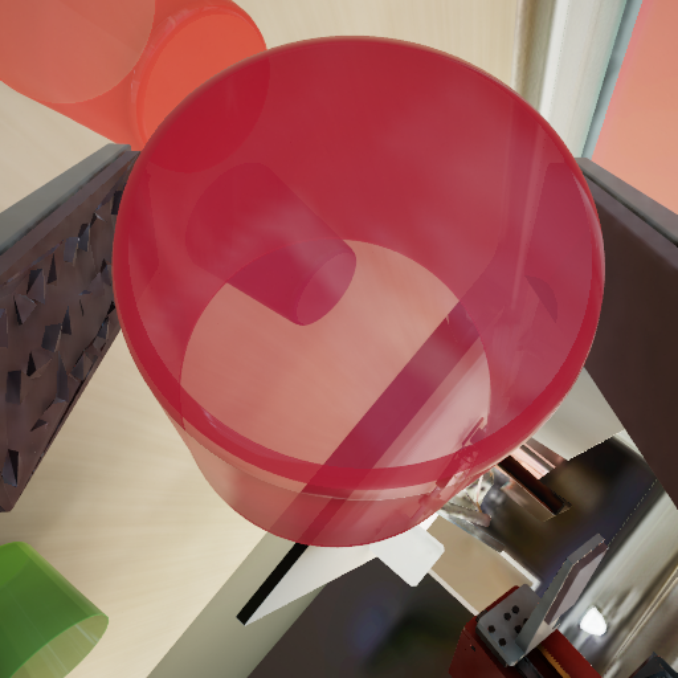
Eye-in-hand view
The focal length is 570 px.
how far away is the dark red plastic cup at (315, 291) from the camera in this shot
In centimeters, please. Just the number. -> 6.1
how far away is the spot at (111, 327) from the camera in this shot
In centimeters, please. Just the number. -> 7.5
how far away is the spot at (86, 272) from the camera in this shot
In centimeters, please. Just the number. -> 6.7
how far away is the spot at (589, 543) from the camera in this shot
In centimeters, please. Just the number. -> 24.1
